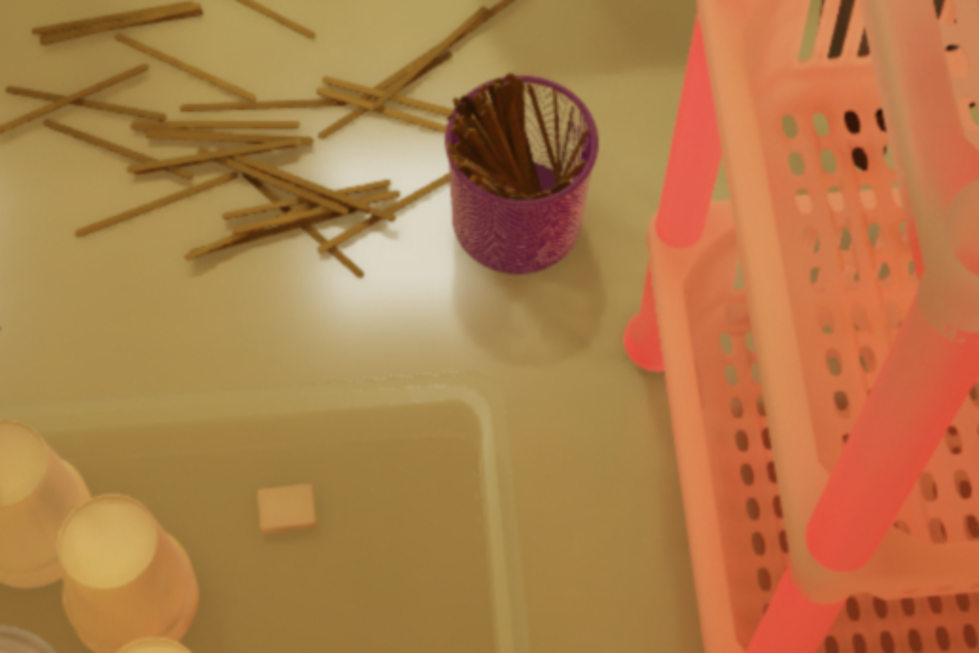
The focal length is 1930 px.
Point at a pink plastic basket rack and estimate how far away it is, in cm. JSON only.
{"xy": [849, 502], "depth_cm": 64.8}
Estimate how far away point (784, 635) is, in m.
0.783
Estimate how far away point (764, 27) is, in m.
0.859
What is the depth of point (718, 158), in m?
0.965
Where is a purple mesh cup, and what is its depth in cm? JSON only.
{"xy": [497, 245], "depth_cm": 116.5}
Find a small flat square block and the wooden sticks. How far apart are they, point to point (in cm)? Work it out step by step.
Small flat square block: pixel (296, 498), depth: about 111.0 cm
Wooden sticks: pixel (495, 148), depth: about 115.6 cm
Gap in the image plane: about 23.3 cm
Depth gap = 115.6 - 111.0 = 4.6 cm
Straight-line distance = sqrt(gap in the image plane^2 + depth gap^2) = sqrt(23.3^2 + 4.6^2) = 23.7 cm
